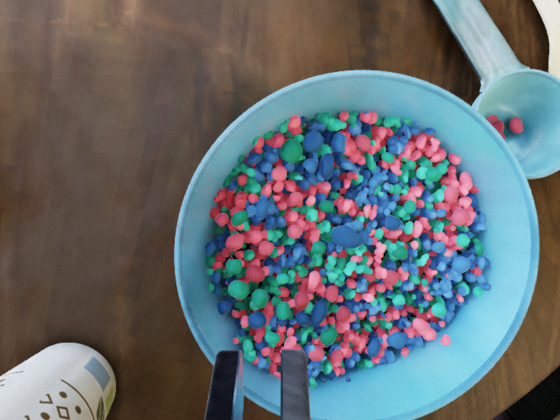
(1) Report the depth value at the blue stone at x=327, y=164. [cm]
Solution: Somewhere near 21.6 centimeters.
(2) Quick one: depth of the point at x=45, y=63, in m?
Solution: 0.260 meters or so.
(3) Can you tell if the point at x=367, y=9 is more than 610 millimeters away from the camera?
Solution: No
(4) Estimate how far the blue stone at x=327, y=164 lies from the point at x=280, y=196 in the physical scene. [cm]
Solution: Roughly 2.9 centimeters in a straight line.
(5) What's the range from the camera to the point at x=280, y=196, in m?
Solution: About 0.224 meters from the camera.
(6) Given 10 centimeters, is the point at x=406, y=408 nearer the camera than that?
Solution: No
